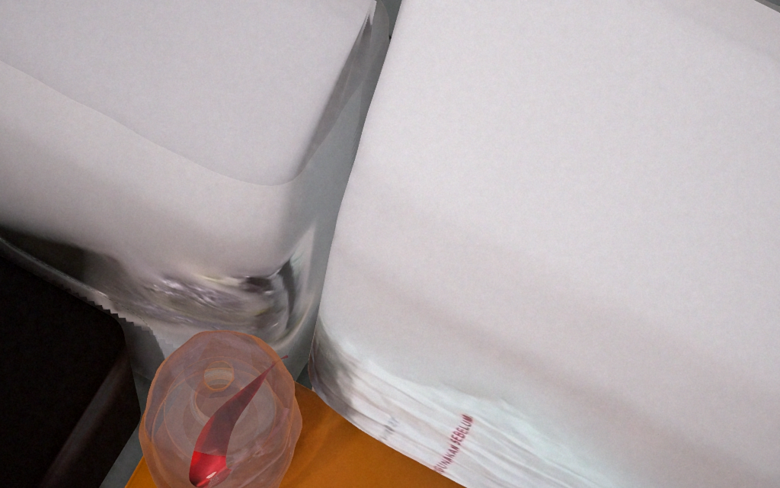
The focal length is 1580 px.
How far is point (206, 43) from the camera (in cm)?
93.1
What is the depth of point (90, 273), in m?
1.25
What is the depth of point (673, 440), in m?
0.93
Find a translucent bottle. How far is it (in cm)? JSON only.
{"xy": [187, 423], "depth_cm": 101.4}
